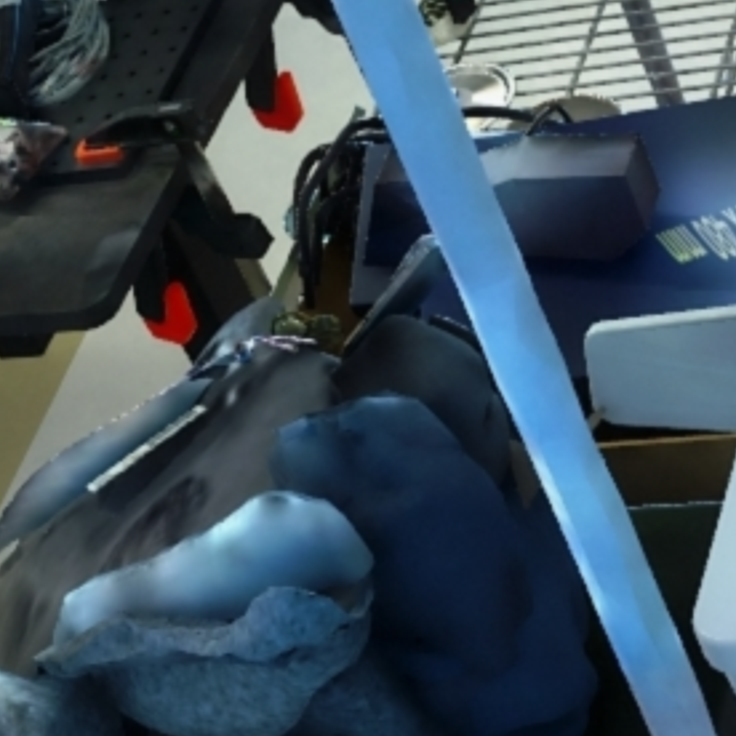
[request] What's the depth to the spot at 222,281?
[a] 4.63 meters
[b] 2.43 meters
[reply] b
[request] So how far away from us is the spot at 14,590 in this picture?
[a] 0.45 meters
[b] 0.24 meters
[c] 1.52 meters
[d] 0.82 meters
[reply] c
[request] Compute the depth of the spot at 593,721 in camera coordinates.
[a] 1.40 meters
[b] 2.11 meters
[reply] a
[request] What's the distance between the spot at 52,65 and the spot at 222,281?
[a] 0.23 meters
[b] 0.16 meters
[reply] a
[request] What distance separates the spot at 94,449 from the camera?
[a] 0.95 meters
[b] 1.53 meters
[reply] b
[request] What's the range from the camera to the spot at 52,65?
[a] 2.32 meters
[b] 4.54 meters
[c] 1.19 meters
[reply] a
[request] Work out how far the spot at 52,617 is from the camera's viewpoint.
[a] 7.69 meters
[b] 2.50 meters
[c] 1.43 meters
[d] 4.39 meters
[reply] c
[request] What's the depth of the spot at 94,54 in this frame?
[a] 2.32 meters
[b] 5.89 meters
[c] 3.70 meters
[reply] a
